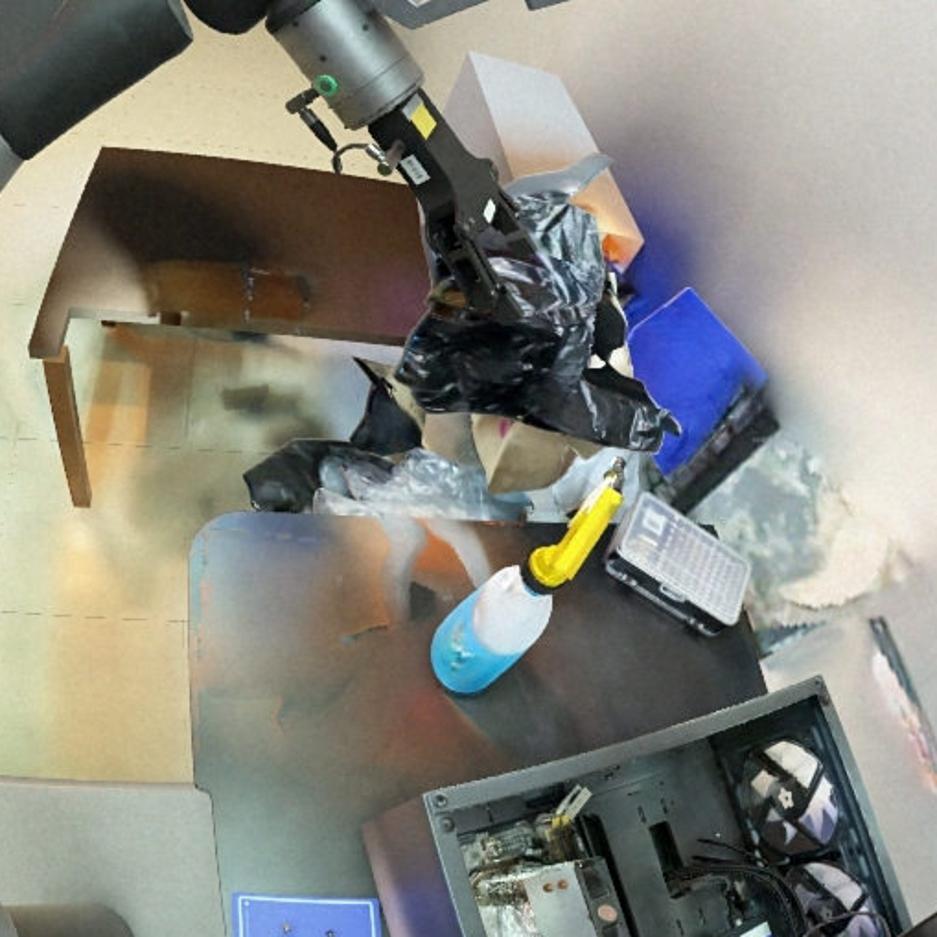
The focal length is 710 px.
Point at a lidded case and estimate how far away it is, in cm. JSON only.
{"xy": [648, 543], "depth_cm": 71.6}
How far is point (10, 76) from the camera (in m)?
0.269
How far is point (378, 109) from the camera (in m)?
0.357
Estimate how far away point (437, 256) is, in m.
0.654
